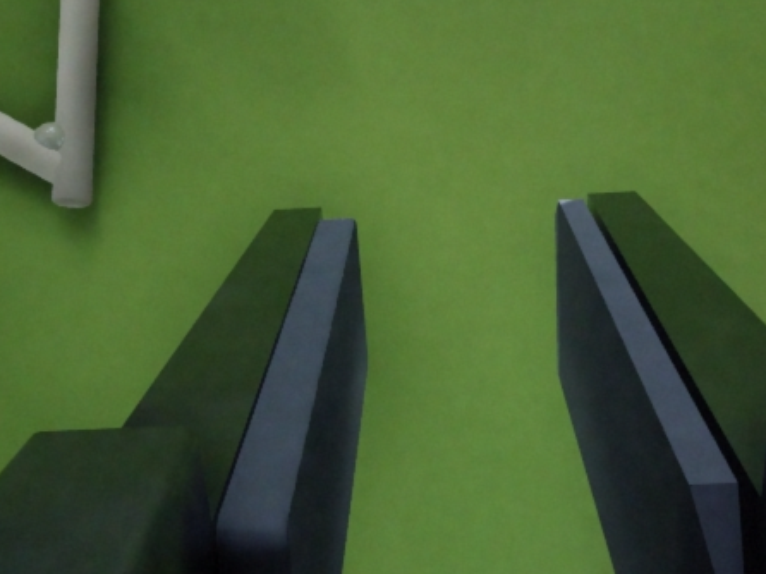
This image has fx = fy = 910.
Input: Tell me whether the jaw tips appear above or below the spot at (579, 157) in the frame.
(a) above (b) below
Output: (b) below
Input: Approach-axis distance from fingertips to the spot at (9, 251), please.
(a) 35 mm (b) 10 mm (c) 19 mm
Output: (a) 35 mm
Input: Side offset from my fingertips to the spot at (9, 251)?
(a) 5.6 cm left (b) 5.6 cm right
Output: (a) 5.6 cm left
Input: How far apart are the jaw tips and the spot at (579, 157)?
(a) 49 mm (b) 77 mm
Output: (a) 49 mm
